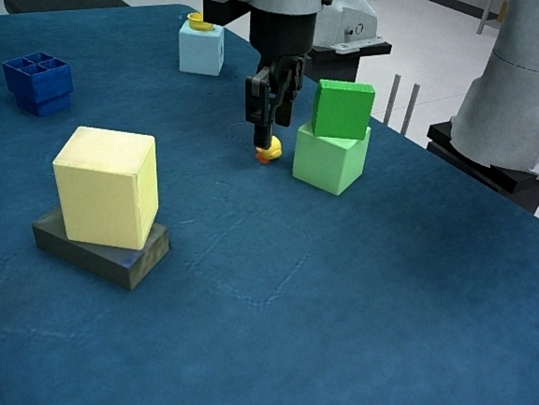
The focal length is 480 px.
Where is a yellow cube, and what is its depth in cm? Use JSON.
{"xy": [109, 180], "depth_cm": 39.2}
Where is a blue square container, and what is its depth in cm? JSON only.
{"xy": [40, 79], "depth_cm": 63.5}
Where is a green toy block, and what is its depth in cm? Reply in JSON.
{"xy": [342, 112], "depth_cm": 55.2}
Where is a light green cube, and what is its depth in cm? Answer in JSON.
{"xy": [341, 162], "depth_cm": 57.0}
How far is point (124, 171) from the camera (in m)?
0.388
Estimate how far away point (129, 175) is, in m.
0.387
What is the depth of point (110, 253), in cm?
42.8
